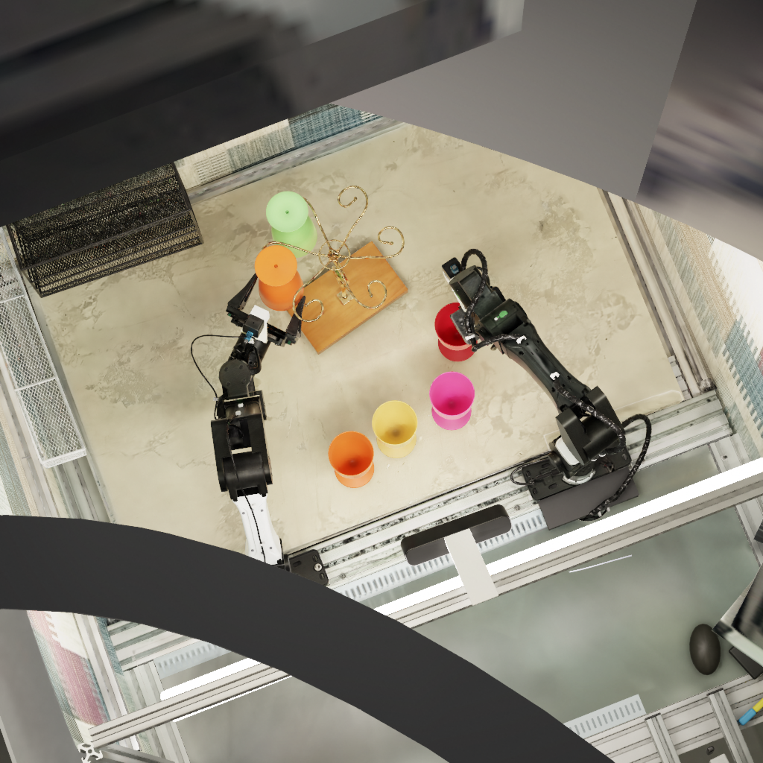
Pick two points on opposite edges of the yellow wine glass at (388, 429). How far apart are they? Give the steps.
Real span: about 8.0 cm
Edge pixels: (373, 429), (416, 429)
Span in pixels = 416 - 373 = 43 px
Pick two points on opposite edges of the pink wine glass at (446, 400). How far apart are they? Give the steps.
Real span: about 8.0 cm
Edge pixels: (430, 400), (473, 400)
Span in pixels = 473 - 430 = 43 px
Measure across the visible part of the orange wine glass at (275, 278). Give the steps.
Real span: about 7.6 cm
Edge pixels: (258, 281), (299, 274)
Span in pixels = sqrt((299 - 258)^2 + (281 - 274)^2) = 42 px
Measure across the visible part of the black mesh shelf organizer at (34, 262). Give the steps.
Real span: about 32.5 cm
Edge pixels: (17, 262), (189, 202)
Span in pixels = sqrt((189 - 17)^2 + (262 - 202)^2) = 182 px
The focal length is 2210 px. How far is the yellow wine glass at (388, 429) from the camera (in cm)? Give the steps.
Distance = focal length * real span / span in pixels = 2210 * 8.0 / 43 = 411.2 cm
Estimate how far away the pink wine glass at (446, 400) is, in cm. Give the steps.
Distance = focal length * real span / span in pixels = 2210 * 8.0 / 43 = 411.2 cm
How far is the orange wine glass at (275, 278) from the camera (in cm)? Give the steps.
Distance = focal length * real span / span in pixels = 2210 * 7.6 / 42 = 399.9 cm
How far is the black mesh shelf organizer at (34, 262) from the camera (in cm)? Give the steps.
Distance = focal length * real span / span in pixels = 2210 * 32.5 / 182 = 394.6 cm
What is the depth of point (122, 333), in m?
4.253
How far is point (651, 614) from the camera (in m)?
4.119
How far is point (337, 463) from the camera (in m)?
4.096
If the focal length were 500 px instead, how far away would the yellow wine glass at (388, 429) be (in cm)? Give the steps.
Distance = focal length * real span / span in pixels = 500 * 8.0 / 43 = 93.0 cm
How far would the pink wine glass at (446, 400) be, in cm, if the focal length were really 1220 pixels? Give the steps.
Distance = focal length * real span / span in pixels = 1220 * 8.0 / 43 = 227.0 cm
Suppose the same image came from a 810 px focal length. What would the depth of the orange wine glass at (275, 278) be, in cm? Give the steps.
Distance = focal length * real span / span in pixels = 810 * 7.6 / 42 = 146.6 cm
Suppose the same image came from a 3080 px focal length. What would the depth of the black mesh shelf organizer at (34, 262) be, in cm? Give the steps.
Distance = focal length * real span / span in pixels = 3080 * 32.5 / 182 = 550.0 cm
